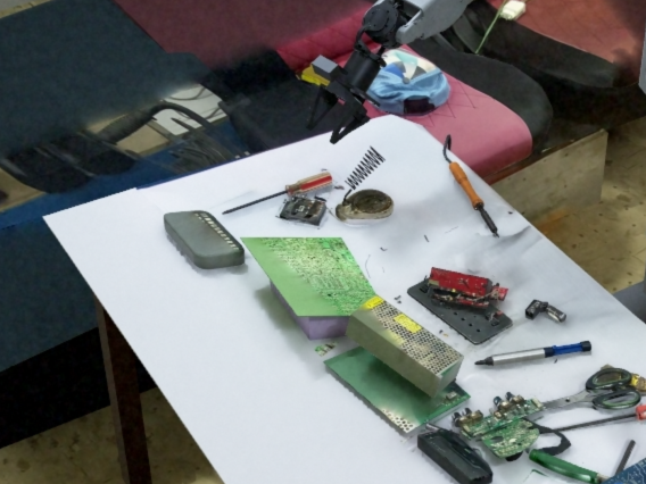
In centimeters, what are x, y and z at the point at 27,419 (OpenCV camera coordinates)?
(-59.8, 36.1, 314.9)

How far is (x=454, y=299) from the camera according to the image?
253.9cm

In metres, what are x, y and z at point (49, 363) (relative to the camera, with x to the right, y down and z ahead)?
(-0.544, 0.241, 3.094)

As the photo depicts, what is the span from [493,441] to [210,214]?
2.293ft

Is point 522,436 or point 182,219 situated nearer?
point 522,436

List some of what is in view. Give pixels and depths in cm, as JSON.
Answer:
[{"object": "metal power supply", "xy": [445, 364], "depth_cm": 234.2}, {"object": "large light green circuit board", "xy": [304, 288], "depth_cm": 249.8}, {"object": "narrow green board", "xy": [513, 414], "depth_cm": 235.0}, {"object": "red circuit board assembly", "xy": [442, 284], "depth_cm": 254.1}]

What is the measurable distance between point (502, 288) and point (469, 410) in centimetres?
28.7

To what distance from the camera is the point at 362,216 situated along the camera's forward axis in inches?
107.23

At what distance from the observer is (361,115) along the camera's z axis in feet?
8.77

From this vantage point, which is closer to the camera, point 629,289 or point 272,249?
point 272,249

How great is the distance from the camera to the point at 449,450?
2.27 metres

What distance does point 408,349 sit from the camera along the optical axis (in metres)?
2.35

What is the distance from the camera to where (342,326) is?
98.19 inches

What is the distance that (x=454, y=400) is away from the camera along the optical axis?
2.38 m

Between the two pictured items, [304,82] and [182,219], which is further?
[304,82]

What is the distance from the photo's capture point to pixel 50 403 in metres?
3.16

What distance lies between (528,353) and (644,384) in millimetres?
183

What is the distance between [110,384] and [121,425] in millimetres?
91
